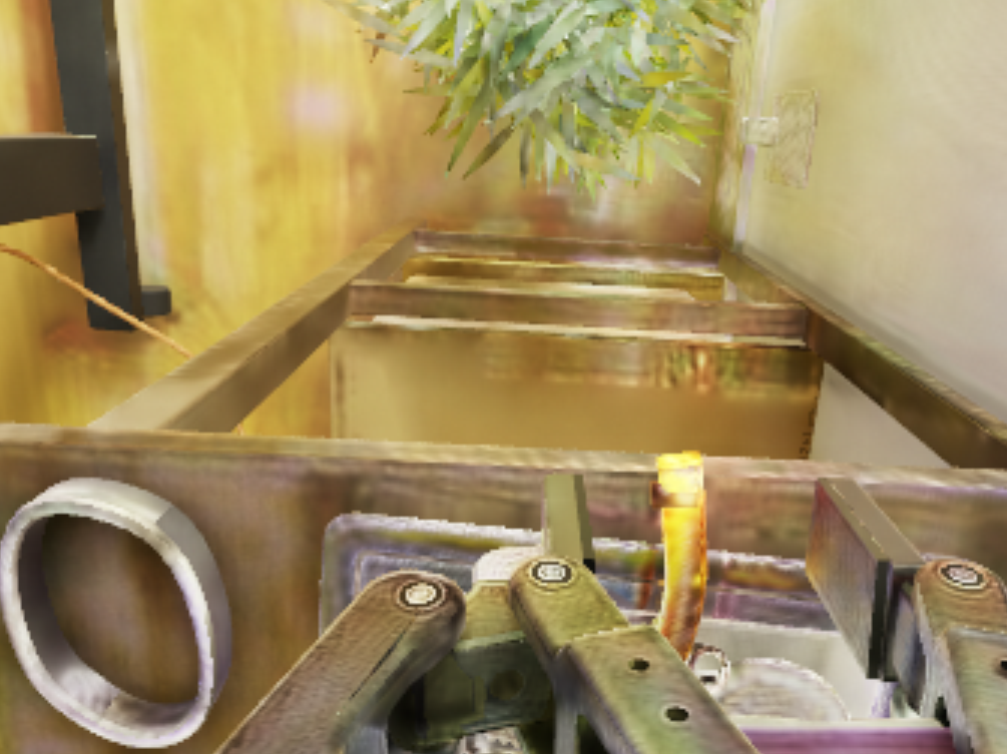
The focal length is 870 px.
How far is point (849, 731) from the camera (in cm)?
9.8
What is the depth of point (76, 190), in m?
0.811
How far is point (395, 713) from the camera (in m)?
0.120
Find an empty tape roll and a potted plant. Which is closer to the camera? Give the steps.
Empty tape roll: at (181, 551), depth ≈ 22.6 cm
Potted plant: at (596, 31), depth ≈ 51.2 cm
Depths: 22.6 < 51.2
Closer to the camera: empty tape roll
